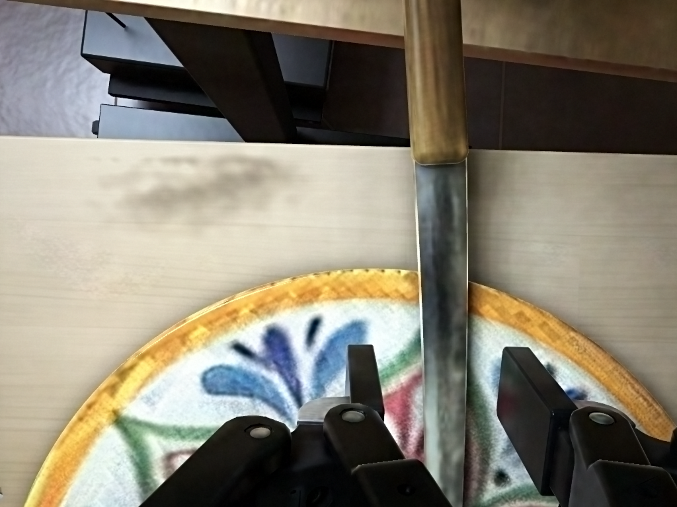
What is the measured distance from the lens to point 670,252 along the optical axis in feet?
0.79

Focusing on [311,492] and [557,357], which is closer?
[311,492]

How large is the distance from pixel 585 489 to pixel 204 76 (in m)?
0.53

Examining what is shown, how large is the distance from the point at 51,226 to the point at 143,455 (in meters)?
0.09

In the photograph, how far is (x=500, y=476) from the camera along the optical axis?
233mm

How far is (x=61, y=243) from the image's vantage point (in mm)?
237

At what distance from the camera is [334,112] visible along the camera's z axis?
1155mm

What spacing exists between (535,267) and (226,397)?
0.13 meters

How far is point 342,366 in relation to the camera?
0.737 ft

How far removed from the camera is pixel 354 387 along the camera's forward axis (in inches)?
5.53

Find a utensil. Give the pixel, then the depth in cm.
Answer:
(443, 53), 20.5 cm

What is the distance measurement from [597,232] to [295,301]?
0.394 ft

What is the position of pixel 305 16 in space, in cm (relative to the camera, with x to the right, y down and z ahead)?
(-1.6, -11.4, 29.4)

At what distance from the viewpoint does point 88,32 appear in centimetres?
95.8

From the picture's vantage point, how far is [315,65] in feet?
3.17

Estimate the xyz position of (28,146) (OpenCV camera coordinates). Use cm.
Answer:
(-11.9, -4.1, 23.7)

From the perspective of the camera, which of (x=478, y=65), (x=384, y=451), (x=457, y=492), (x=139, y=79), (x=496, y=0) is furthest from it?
(x=478, y=65)

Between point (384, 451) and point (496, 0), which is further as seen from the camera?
point (496, 0)
